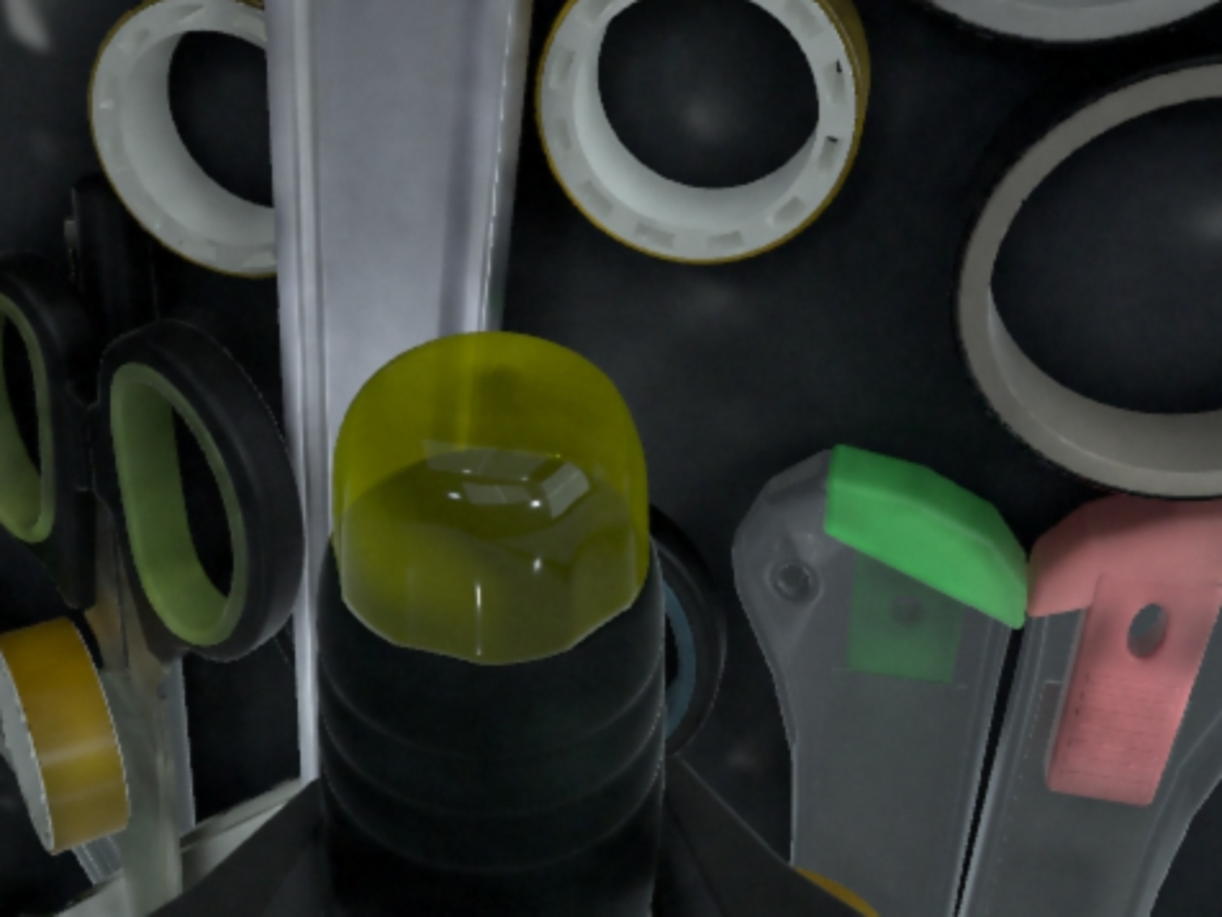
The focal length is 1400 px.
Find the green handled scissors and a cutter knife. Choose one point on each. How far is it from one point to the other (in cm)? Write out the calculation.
Green handled scissors: pixel (68, 517), depth ≈ 19.8 cm
Cutter knife: pixel (925, 684), depth ≈ 18.4 cm
Offset in the image plane ≈ 11.9 cm
Depth offset = 19.8 - 18.4 = 1.4 cm
Total distance = √(offset in the image plane² + depth offset²) = √(11.9² + 1.4²) = 12.0 cm
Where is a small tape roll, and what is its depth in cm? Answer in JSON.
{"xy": [576, 39], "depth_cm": 14.9}
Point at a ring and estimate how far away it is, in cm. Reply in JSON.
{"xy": [1051, 430], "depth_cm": 15.7}
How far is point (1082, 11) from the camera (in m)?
0.134
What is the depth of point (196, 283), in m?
0.193
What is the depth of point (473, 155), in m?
0.149
